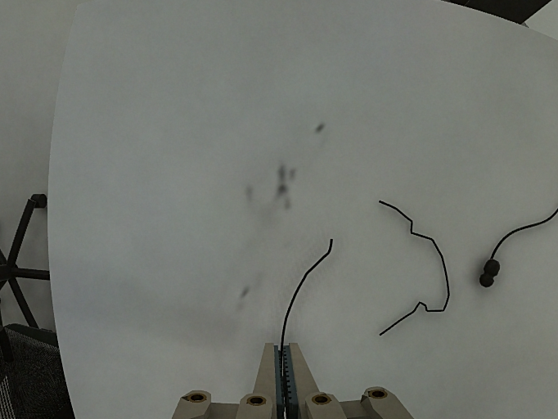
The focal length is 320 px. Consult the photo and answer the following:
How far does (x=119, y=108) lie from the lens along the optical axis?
17.3cm

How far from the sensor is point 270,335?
0.173 m

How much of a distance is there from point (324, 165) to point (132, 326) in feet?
0.484

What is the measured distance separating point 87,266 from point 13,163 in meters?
1.145

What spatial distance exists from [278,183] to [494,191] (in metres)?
0.144

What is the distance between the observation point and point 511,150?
0.594 feet

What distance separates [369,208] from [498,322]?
5.09 inches

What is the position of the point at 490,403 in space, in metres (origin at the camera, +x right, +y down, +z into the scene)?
(0.163, 0.147, 0.176)

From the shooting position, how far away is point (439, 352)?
0.576ft

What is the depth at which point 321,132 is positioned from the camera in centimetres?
17.7

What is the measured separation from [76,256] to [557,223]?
341 mm

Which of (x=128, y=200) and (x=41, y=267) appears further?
(x=41, y=267)

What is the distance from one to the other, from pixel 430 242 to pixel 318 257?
0.228 ft

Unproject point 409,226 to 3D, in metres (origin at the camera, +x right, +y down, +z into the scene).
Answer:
(0.076, 0.010, 0.177)

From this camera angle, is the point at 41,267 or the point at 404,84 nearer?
the point at 404,84

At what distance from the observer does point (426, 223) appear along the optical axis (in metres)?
0.177

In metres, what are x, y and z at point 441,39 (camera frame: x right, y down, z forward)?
(0.114, -0.117, 0.182)

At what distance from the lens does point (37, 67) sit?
35.57 inches

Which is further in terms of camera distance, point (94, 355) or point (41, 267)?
point (41, 267)

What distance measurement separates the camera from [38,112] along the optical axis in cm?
90.0

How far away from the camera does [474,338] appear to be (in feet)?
0.580
